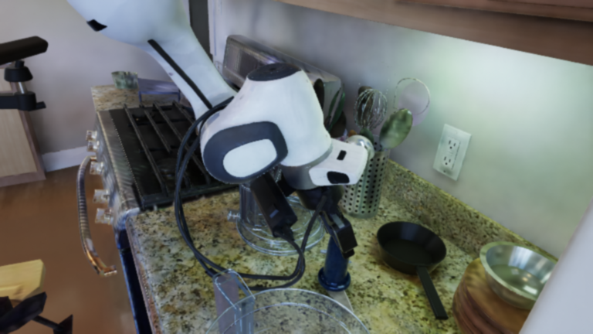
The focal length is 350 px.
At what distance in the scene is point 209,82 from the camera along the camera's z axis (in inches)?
20.34

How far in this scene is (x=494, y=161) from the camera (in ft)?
2.319

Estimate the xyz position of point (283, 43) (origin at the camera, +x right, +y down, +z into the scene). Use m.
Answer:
(-0.049, -0.476, 1.357)

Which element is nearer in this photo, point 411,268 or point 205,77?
point 205,77

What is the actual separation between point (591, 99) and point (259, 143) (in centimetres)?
52.6

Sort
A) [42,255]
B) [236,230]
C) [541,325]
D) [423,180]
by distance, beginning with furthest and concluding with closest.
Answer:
[42,255] > [423,180] > [236,230] > [541,325]

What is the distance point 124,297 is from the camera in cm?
170.9

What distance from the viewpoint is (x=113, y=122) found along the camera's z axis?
4.226 ft

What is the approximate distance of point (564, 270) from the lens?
6.2cm

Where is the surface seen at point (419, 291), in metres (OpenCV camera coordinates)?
(0.240, 0.243, 0.683)

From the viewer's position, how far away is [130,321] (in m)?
1.595

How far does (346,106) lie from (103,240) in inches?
67.91

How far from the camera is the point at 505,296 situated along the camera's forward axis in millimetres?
545

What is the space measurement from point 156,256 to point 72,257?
5.094ft

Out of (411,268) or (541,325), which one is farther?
(411,268)

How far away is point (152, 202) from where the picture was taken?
860 mm

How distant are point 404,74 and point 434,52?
9.9 centimetres
